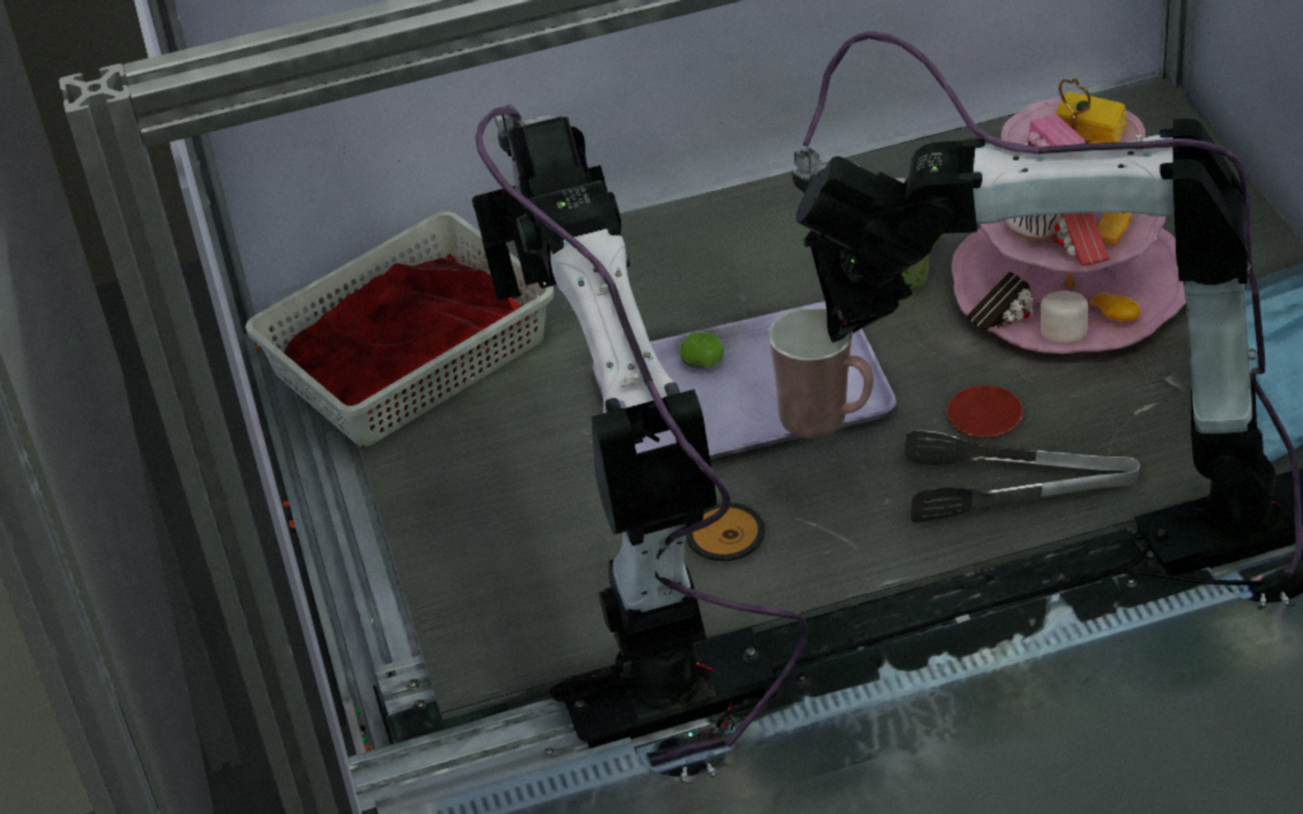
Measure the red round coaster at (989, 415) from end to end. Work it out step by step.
Physical size: about 8.2 cm
Endpoints: (946, 412), (1022, 412)
Apparent size = 1022 - 946 = 76 px
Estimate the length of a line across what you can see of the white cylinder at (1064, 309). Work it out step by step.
Physical size: about 6.1 cm
Endpoints: (1064, 289), (1064, 343)
Apparent size = 343 - 289 = 54 px
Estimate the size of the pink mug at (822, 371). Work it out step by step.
Physical size: about 12.9 cm
Endpoints: (814, 307), (830, 433)
Apparent size = sqrt((830 - 814)^2 + (433 - 307)^2) = 127 px
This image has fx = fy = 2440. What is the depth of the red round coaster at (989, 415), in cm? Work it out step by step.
Distance = focal length * physical size / apparent size = 2440 * 8.2 / 76 = 263.3 cm
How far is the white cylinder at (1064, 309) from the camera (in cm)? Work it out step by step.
Distance = focal length * physical size / apparent size = 2440 * 6.1 / 54 = 275.6 cm
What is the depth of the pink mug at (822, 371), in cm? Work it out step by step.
Distance = focal length * physical size / apparent size = 2440 * 12.9 / 127 = 247.8 cm
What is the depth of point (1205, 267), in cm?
221.9
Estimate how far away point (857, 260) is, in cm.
233.2
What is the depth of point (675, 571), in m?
2.22
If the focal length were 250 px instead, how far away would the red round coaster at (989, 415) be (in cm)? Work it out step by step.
Distance = focal length * physical size / apparent size = 250 * 8.2 / 76 = 27.0 cm
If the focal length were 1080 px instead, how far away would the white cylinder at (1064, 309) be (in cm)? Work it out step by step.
Distance = focal length * physical size / apparent size = 1080 * 6.1 / 54 = 122.0 cm
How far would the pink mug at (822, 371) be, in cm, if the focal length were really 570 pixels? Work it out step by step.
Distance = focal length * physical size / apparent size = 570 * 12.9 / 127 = 57.9 cm
